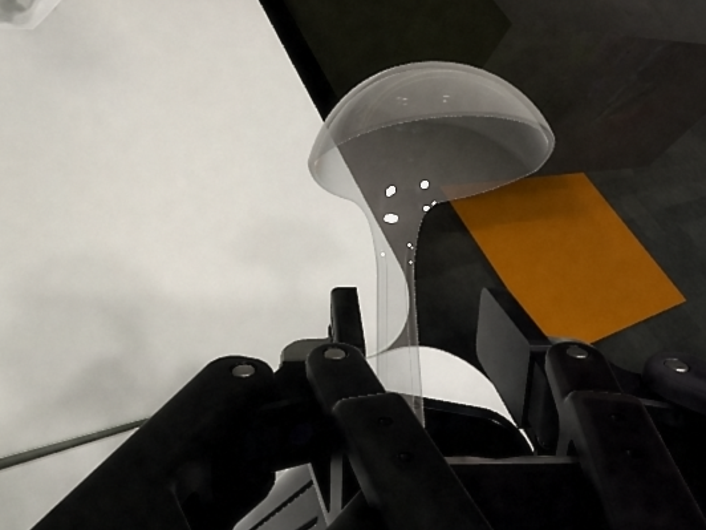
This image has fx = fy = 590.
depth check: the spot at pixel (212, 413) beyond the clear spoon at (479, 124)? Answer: No
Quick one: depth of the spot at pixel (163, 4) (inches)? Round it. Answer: Roughly 16 inches
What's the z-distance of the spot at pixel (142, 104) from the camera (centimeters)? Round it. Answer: Roughly 35 centimeters
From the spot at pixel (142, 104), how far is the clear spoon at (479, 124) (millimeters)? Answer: Roughly 257 millimeters
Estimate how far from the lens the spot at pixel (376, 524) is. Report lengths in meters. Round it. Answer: Roughly 0.08 meters
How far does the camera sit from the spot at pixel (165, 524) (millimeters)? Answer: Roughly 78 millimeters
